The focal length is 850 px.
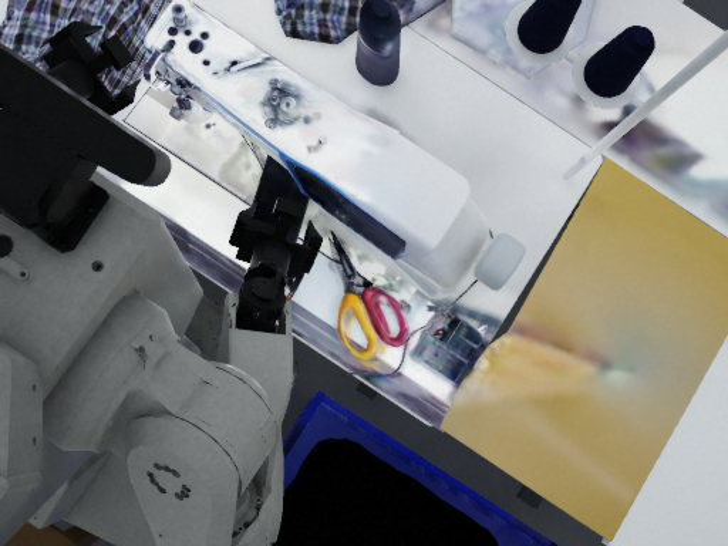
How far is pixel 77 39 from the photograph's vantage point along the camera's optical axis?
1.190 m

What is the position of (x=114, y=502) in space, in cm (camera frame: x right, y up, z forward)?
(-46.3, -42.6, 156.8)

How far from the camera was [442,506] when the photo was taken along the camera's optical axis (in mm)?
1745

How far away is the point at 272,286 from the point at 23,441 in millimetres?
589

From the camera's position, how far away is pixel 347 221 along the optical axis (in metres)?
1.211

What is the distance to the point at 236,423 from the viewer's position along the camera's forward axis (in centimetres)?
74.6

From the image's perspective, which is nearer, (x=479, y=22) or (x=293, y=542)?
(x=479, y=22)

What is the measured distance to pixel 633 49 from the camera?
1014 millimetres

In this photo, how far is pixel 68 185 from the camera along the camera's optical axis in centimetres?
63.0

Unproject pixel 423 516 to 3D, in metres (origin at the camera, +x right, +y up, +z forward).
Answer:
(0.119, -0.492, 1.708)

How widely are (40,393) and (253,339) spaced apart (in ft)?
1.606

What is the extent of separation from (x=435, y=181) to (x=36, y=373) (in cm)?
65.0

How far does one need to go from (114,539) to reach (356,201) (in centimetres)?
86.1

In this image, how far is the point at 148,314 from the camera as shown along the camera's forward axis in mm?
761

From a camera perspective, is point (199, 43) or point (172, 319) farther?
point (199, 43)

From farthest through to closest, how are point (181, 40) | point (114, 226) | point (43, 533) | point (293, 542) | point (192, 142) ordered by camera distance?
1. point (293, 542)
2. point (43, 533)
3. point (192, 142)
4. point (181, 40)
5. point (114, 226)

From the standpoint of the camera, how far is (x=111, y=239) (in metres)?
0.690
